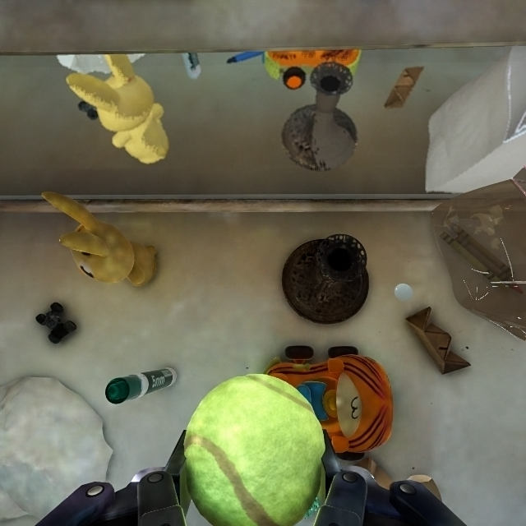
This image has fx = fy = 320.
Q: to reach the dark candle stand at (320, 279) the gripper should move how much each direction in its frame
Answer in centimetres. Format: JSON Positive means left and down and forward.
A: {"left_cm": -6.0, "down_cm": -8.3, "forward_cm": 15.2}
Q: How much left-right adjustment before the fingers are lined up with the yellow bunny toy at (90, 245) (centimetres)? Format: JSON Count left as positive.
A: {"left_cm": 12.5}
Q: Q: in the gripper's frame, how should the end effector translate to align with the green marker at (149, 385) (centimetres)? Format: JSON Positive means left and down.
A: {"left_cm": 8.5, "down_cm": -0.1}
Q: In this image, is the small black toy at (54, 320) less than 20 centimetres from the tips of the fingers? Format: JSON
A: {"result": false}
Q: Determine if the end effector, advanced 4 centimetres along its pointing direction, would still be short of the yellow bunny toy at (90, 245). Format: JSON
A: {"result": true}
